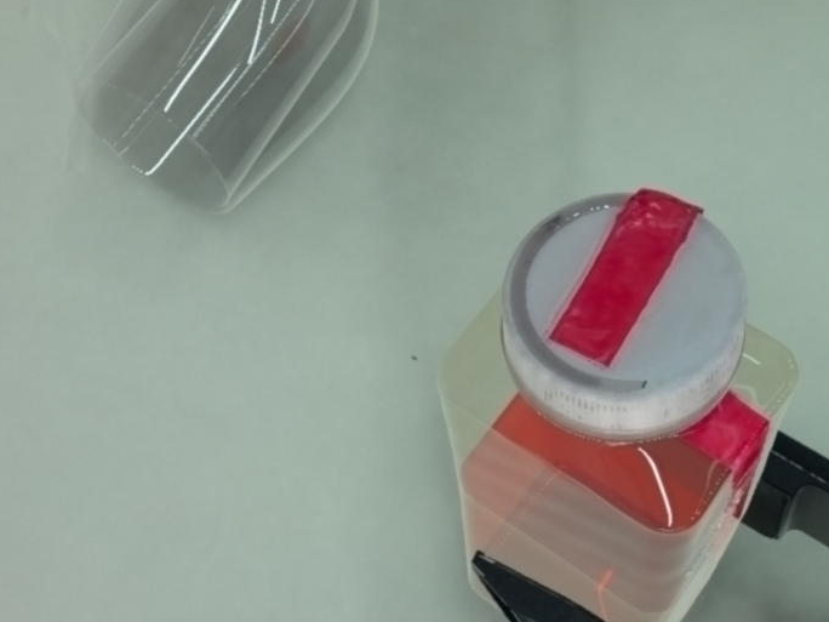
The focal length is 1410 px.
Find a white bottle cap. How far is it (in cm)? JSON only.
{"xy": [600, 275], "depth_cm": 22.5}
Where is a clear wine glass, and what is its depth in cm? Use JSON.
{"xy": [269, 62], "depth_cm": 38.2}
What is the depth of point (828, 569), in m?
0.369
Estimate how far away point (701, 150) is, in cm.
42.1
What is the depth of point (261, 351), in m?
0.412
